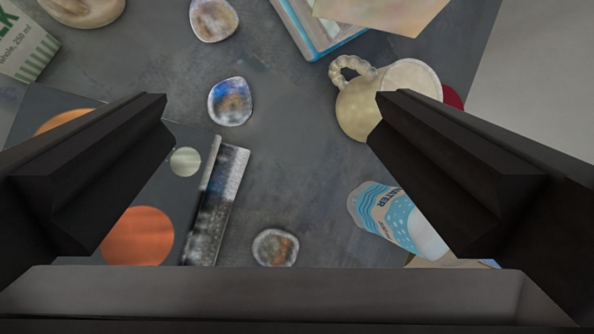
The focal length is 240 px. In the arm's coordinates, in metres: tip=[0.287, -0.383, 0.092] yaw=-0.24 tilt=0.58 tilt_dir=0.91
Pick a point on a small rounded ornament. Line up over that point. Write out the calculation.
Small rounded ornament: pixel (229, 106)
Going straight down, the gripper lands at: (231, 136)
Gap right in the image ≈ -0.002 m
Gap up in the image ≈ 0.035 m
Image right, in the arm's axes = (cos(yaw), sin(yaw)) = (cos(-0.24), sin(-0.24)) = (0.971, -0.238)
Image up, in the arm's axes = (-sin(yaw), cos(yaw)) = (0.238, 0.971)
Move = gap right · image right + gap up · image up = -0.002 · (0.971, -0.238) + 0.035 · (0.238, 0.971) = (0.006, 0.034) m
Goal = tip + move = (0.287, -0.383) + (0.006, 0.034) = (0.293, -0.349) m
Length of the move = √(0.006² + 0.034²) = 0.035 m
Lined up to begin with (within 0.02 m)? 0.035 ≥ 0.02, so no
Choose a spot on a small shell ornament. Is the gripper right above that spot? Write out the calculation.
Small shell ornament: pixel (215, 27)
Going straight down, the gripper lands at: (231, 136)
Gap right in the image ≈ -0.019 m
Gap up in the image ≈ 0.130 m
Image right, in the arm's axes = (cos(yaw), sin(yaw)) = (cos(-0.24), sin(-0.24)) = (0.971, -0.238)
Image up, in the arm's axes = (-sin(yaw), cos(yaw)) = (0.238, 0.971)
Move = gap right · image right + gap up · image up = -0.019 · (0.971, -0.238) + 0.130 · (0.238, 0.971) = (0.012, 0.131) m
Goal = tip + move = (0.287, -0.383) + (0.012, 0.131) = (0.299, -0.252) m
Length of the move = √(0.012² + 0.131²) = 0.132 m
Lined up (within 0.02 m)? 0.132 ≥ 0.02, so no
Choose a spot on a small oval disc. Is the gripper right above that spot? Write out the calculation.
Small oval disc: pixel (271, 250)
Going straight down, the gripper lands at: (231, 136)
Gap right in the image ≈ 0.049 m
Gap up in the image ≈ -0.139 m
Image right, in the arm's axes = (cos(yaw), sin(yaw)) = (cos(-0.24), sin(-0.24)) = (0.971, -0.238)
Image up, in the arm's axes = (-sin(yaw), cos(yaw)) = (0.238, 0.971)
Move = gap right · image right + gap up · image up = 0.049 · (0.971, -0.238) + (-0.139) · (0.238, 0.971) = (0.014, -0.147) m
Goal = tip + move = (0.287, -0.383) + (0.014, -0.147) = (0.301, -0.530) m
Length of the move = √(0.014² + (-0.147)²) = 0.148 m
Lined up (within 0.02 m)? 0.148 ≥ 0.02, so no
